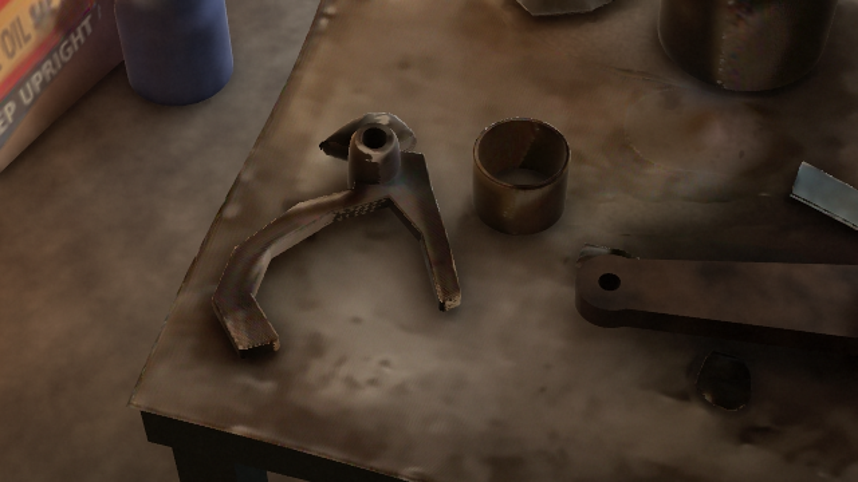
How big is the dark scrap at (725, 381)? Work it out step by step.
True size ≈ 3.2 cm
Opposite edges: (698, 372), (752, 390)
Size in pixels = sqrt((752 - 698)^2 + (390 - 372)^2) = 57 px
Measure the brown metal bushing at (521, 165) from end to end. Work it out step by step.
True size ≈ 7.3 cm
Opposite edges: (521, 117), (521, 235)
Size in pixels = 235 - 117 = 118 px
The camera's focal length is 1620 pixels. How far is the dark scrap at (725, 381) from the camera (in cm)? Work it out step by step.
Distance = focal length * true size / size in pixels = 1620 * 3.2 / 57 = 90.9 cm
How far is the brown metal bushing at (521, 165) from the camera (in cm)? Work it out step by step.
Distance = focal length * true size / size in pixels = 1620 * 7.3 / 118 = 100.2 cm
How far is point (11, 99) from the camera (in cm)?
155.7
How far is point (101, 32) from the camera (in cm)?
163.6
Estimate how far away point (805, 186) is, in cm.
102.5
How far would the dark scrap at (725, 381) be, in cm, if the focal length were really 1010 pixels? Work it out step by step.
Distance = focal length * true size / size in pixels = 1010 * 3.2 / 57 = 56.7 cm
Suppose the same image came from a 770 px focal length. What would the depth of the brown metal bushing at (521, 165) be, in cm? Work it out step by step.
Distance = focal length * true size / size in pixels = 770 * 7.3 / 118 = 47.6 cm
